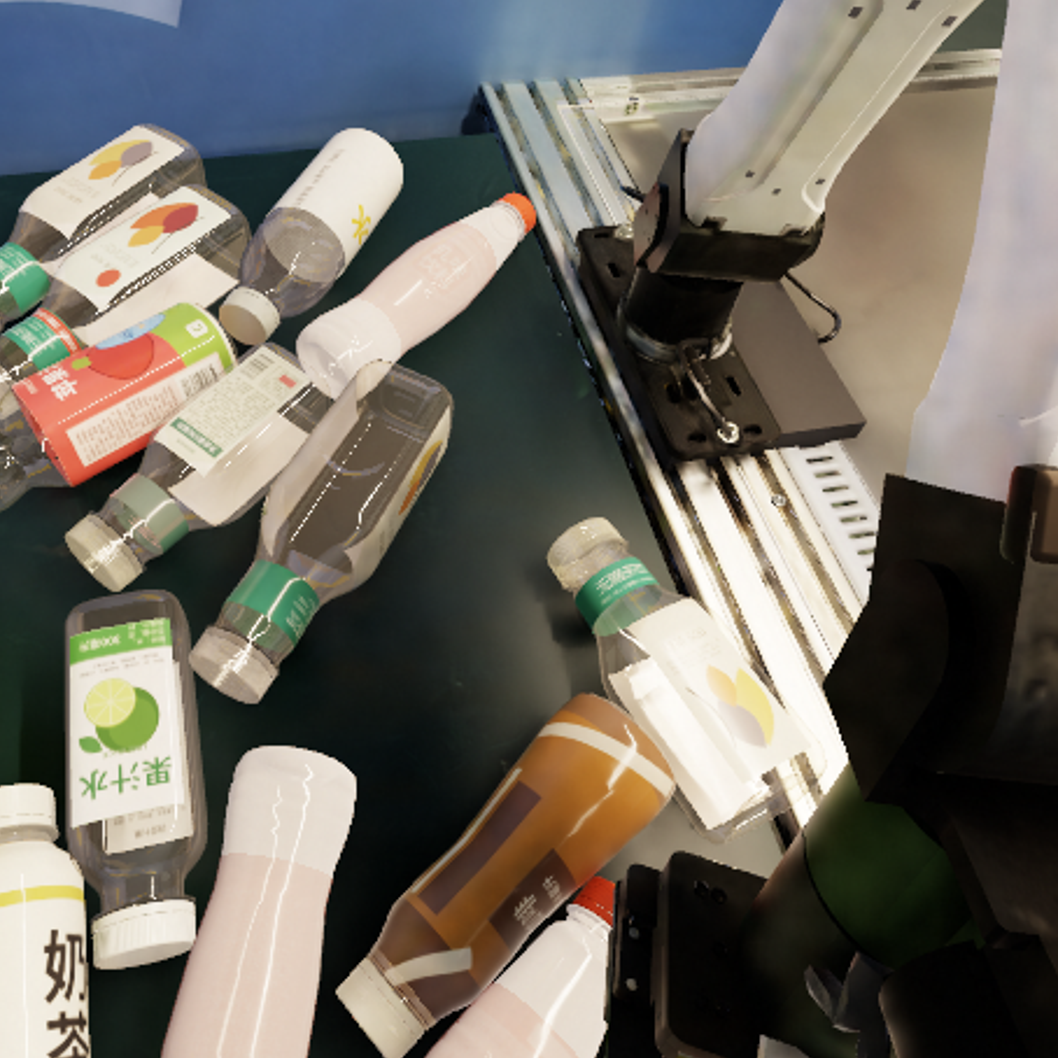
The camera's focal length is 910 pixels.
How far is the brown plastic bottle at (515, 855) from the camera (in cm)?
36.8
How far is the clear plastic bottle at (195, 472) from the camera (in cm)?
49.8
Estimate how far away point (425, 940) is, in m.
0.356
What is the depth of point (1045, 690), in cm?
18.1
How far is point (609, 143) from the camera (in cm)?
75.4
